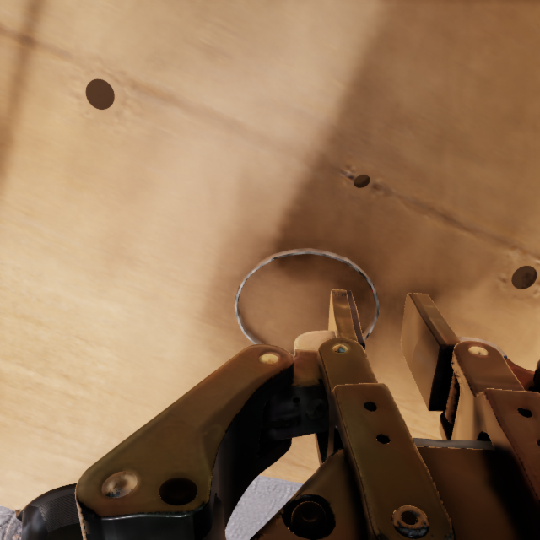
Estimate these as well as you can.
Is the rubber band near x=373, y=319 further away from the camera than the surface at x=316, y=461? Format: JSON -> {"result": false}
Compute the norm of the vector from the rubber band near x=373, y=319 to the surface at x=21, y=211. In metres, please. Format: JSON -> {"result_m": 0.133}
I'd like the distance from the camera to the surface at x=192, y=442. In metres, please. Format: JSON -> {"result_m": 0.089}
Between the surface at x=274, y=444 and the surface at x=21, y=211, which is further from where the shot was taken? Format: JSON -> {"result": "surface at x=21, y=211"}
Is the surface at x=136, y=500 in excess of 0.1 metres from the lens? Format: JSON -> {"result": false}
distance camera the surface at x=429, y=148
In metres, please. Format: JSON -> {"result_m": 0.157}
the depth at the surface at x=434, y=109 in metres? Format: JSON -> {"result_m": 0.153}
